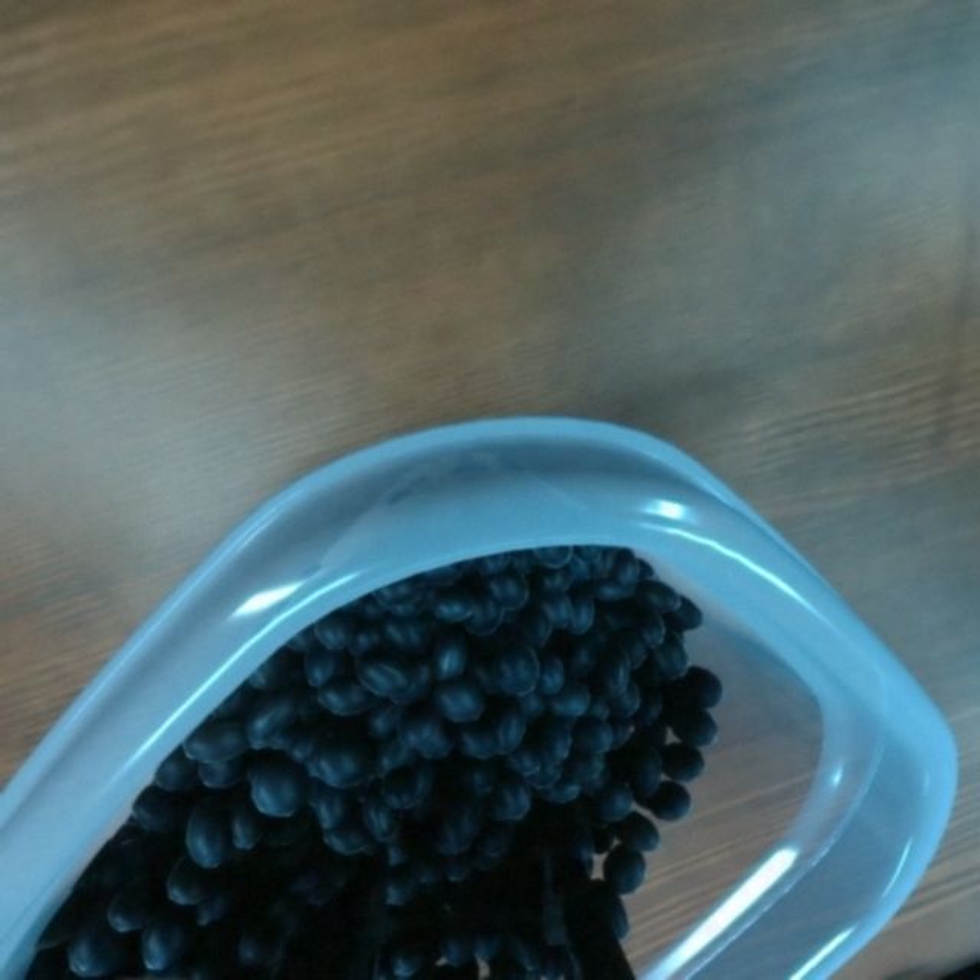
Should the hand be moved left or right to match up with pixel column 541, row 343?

Right.

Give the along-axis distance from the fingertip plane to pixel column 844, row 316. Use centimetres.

About 6.0 centimetres.

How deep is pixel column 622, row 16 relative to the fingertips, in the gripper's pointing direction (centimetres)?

About 4.6 centimetres.

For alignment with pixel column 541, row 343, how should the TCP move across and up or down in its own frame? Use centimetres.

Right 1.7 centimetres / up 10.8 centimetres.

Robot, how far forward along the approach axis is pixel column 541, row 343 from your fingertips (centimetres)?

About 4.6 centimetres.

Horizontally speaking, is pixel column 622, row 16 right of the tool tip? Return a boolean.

True

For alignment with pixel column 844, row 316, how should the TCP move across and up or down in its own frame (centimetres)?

Right 10.0 centimetres / up 11.5 centimetres.

